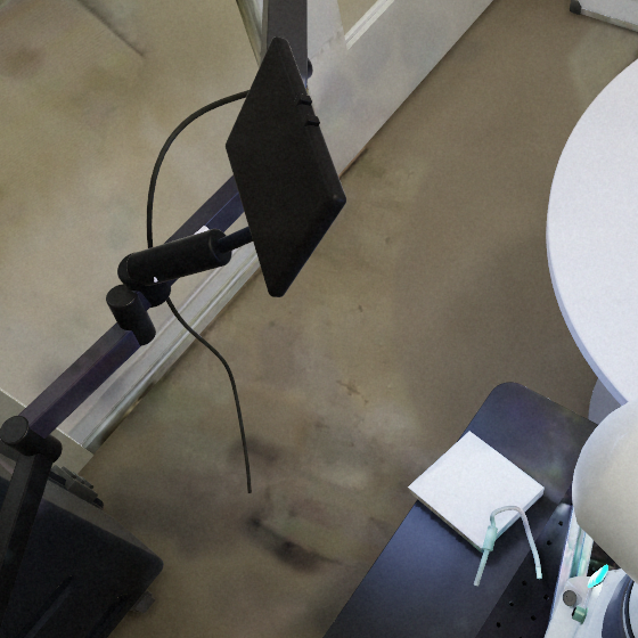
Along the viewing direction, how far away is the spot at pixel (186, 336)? 192.6 cm
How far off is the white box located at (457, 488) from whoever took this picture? 71.8 cm
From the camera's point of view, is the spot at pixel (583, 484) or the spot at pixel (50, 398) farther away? the spot at pixel (50, 398)
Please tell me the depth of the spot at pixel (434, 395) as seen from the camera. 171.2 cm
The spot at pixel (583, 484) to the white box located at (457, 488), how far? 38.1 cm
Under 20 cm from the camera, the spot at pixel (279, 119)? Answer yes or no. no
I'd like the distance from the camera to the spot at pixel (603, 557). 66.9 cm
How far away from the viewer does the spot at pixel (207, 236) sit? 55.8 cm
